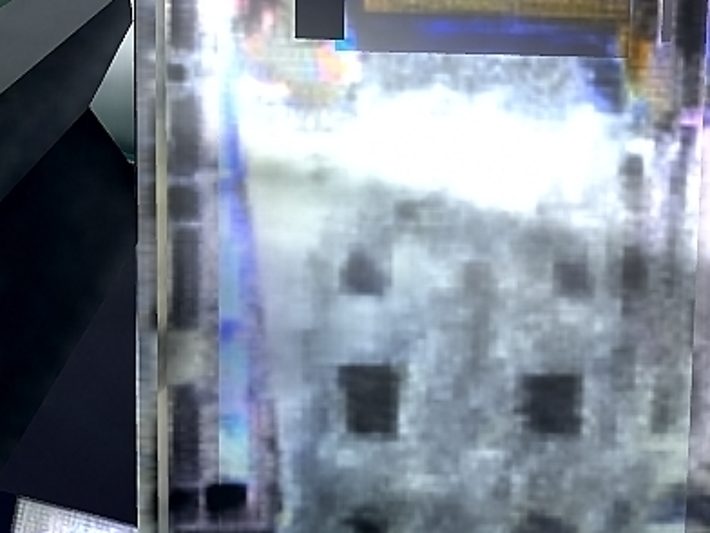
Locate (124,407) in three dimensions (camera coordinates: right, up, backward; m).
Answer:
(-0.035, -0.021, -0.174)

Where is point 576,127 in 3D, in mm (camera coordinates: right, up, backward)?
(20, 13, -98)

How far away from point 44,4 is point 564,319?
2.04 inches

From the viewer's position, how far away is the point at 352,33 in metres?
0.097

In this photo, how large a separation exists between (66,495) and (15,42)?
0.115 meters

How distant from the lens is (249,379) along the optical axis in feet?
0.334

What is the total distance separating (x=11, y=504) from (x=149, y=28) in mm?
108

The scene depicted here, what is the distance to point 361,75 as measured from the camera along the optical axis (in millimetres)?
98

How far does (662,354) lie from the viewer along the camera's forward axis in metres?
0.101

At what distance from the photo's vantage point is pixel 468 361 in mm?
101

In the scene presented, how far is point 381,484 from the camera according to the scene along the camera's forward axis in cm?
10.3

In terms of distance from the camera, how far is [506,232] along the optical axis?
3.91 inches

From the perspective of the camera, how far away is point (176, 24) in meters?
0.098

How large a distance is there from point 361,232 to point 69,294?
2.8 centimetres

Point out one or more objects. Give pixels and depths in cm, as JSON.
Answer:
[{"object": "partly assembled phone", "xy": [486, 231], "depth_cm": 9.9}]
